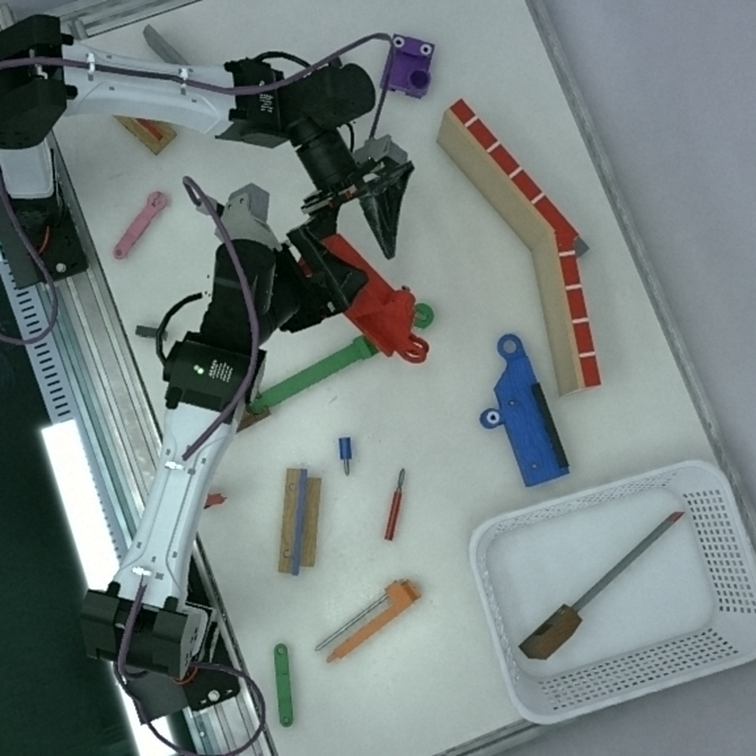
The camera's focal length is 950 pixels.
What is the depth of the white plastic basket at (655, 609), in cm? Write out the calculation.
Real span: about 35.3 cm
Edge pixels: (488, 630), (750, 548)
Apparent span = sqrt((750 - 488)^2 + (630 - 548)^2) = 275 px
Distance = focal length * real span / apparent span = 950 * 35.3 / 275 = 121.9 cm
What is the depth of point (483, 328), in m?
1.341
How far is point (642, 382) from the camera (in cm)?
134.2
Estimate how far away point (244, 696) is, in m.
1.268
